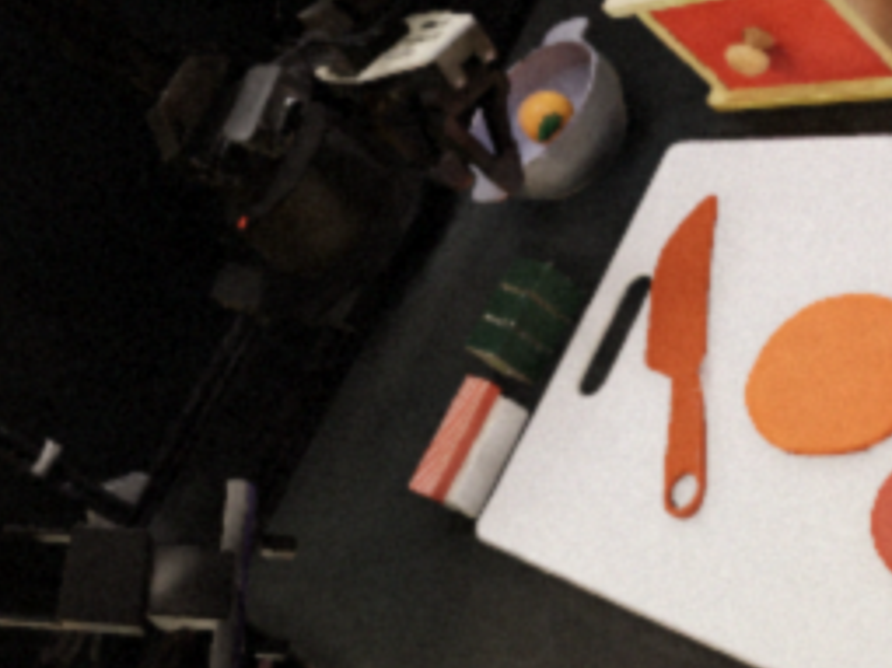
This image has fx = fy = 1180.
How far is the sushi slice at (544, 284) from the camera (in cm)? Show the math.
Real size ≈ 4.9 cm
Edges: (511, 266), (580, 305)
Apparent size = √((580 - 511)² + (305 - 266)²) = 79 px
Depth = focal length × real size / apparent size = 1180 × 4.9 / 79 = 73.2 cm
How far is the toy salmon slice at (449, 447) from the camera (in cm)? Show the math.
Real size ≈ 7.7 cm
Edges: (424, 496), (485, 381)
Apparent size = √((485 - 424)² + (496 - 381)²) = 130 px
Depth = focal length × real size / apparent size = 1180 × 7.7 / 130 = 69.9 cm
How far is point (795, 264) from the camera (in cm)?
61.3
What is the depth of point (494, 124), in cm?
69.9
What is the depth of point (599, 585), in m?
0.59
